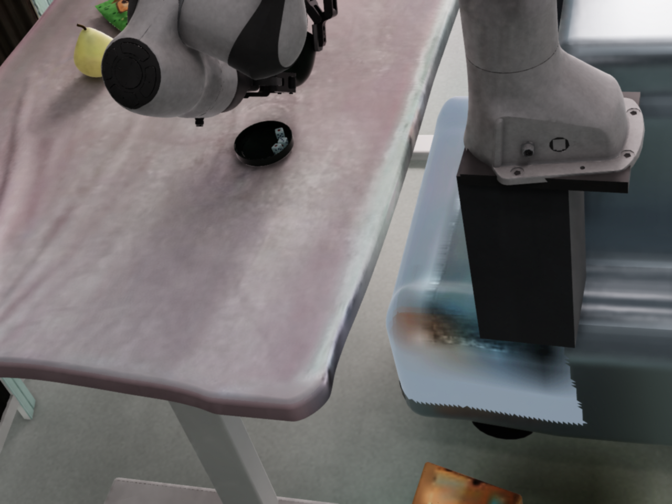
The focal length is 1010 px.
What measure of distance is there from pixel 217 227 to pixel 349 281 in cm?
21.3

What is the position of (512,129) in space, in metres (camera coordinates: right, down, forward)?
(0.212, -0.146, 1.211)

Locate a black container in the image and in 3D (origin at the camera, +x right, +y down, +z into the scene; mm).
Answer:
(249, 146), at (-120, -147, 1404)

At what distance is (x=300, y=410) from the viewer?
43.29 inches

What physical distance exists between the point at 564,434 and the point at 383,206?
0.631 metres

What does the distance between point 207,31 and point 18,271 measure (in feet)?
1.590

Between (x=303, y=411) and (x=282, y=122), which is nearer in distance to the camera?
(x=303, y=411)

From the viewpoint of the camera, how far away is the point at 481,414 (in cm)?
171.7

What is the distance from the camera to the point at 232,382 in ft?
3.690

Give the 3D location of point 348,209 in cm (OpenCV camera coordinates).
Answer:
(1.6, -5.4, 128.2)

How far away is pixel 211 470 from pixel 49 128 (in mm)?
617

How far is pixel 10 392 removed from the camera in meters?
2.037

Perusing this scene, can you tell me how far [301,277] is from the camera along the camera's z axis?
1216mm

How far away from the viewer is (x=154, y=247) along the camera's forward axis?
4.280 ft

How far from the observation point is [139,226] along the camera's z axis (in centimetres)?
133.9

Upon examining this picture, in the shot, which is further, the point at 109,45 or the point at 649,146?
the point at 649,146

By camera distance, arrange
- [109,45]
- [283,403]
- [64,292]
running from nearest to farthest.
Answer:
1. [109,45]
2. [283,403]
3. [64,292]

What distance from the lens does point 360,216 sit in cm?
127.0
